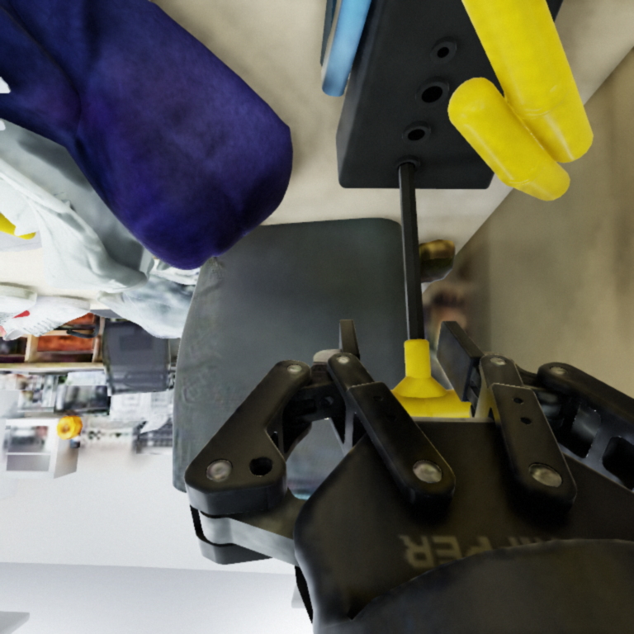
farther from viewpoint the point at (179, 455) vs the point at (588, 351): The point at (179, 455).
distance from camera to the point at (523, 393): 10.1cm.
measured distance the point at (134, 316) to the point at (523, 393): 62.2cm.
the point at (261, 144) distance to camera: 21.2cm.
